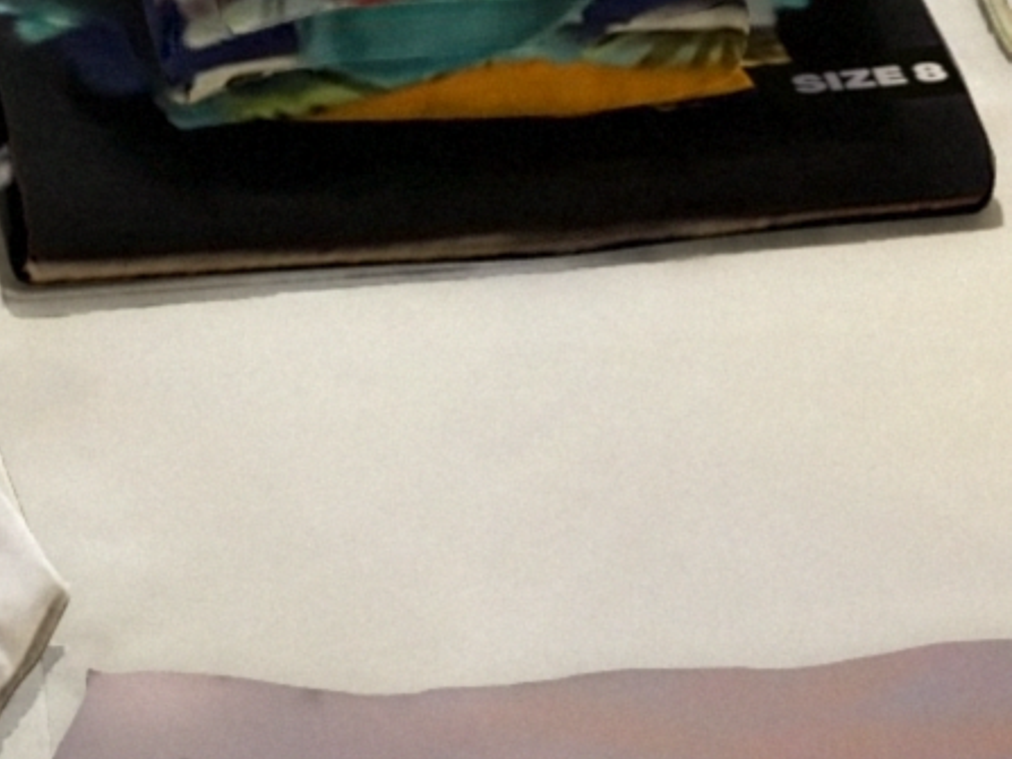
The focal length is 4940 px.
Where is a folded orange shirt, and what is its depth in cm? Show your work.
Pixel: (549, 73)
Endpoints: (289, 120), (749, 33)
Apparent size = sqrt((749 - 289)^2 + (120 - 33)^2) = 468 px
Actual size ≈ 14.9 cm
Depth = focal length * actual size / apparent size = 4940 * 14.9 / 468 = 157.3 cm
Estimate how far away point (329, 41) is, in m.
1.532
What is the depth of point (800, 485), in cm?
145.5
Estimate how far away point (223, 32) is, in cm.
152.4
